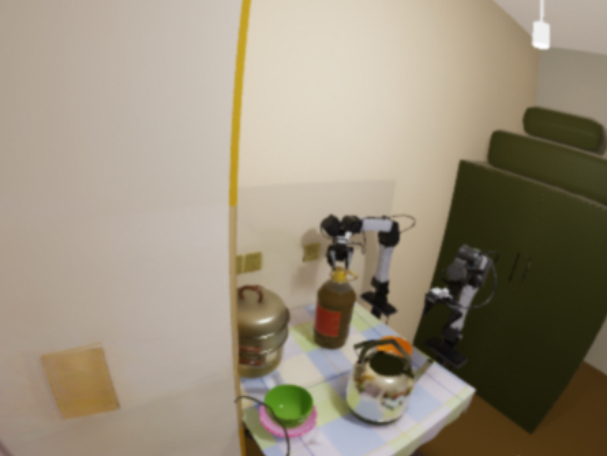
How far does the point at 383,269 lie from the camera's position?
5.092 ft

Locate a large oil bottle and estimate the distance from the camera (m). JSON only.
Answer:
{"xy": [323, 331], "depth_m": 1.275}

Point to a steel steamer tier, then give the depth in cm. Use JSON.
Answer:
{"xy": [258, 343], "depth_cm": 103.5}

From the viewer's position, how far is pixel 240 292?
3.618 feet

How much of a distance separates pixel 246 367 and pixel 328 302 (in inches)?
15.47

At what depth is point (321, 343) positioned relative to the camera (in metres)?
1.299

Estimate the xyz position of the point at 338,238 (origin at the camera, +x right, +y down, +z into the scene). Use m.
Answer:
(0.134, 0.038, 1.233)

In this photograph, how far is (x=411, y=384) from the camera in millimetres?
915

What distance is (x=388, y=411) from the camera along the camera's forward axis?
89.6 centimetres

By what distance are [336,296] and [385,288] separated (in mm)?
453

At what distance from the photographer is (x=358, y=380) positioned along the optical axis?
3.090 ft

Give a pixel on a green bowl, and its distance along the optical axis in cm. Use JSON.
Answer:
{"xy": [291, 407], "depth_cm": 95.7}

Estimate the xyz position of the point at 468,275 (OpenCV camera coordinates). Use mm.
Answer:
(545, 154, 985)

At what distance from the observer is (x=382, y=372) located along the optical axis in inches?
43.89

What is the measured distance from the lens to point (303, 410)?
36.94 inches

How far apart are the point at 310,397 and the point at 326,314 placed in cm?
37.6

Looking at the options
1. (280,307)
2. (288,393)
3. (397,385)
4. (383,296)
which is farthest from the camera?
(383,296)

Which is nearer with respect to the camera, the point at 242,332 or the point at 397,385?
the point at 397,385

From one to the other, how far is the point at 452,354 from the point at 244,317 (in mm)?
917

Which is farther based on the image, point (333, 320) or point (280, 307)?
point (333, 320)

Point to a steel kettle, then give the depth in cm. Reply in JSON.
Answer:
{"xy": [383, 392], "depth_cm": 88.5}
